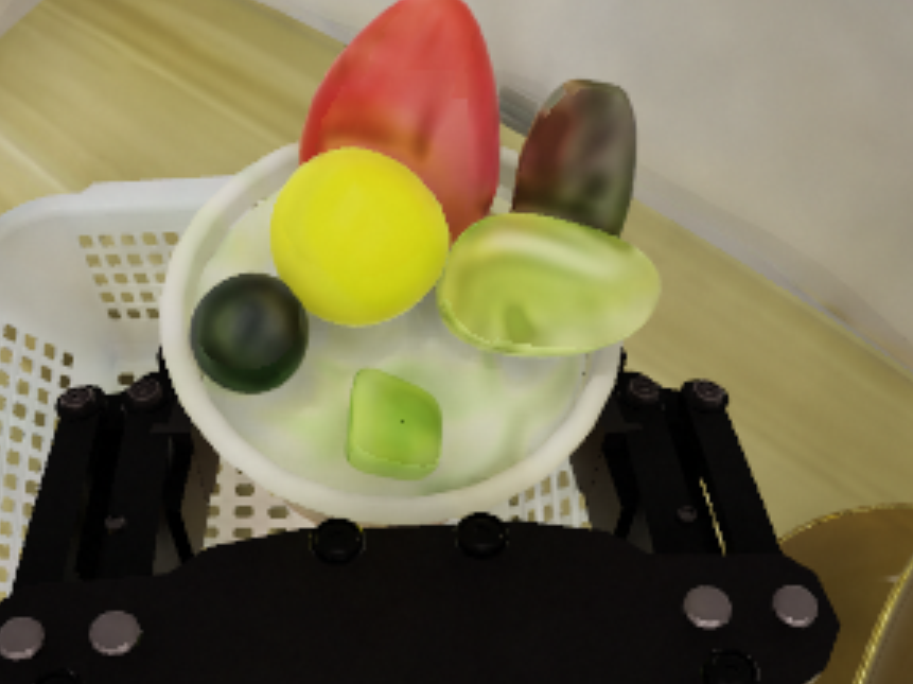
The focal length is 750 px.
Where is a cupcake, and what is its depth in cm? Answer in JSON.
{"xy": [392, 326], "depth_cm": 10.3}
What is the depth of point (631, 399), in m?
0.101
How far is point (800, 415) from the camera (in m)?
0.329
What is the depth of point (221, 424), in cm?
9.5
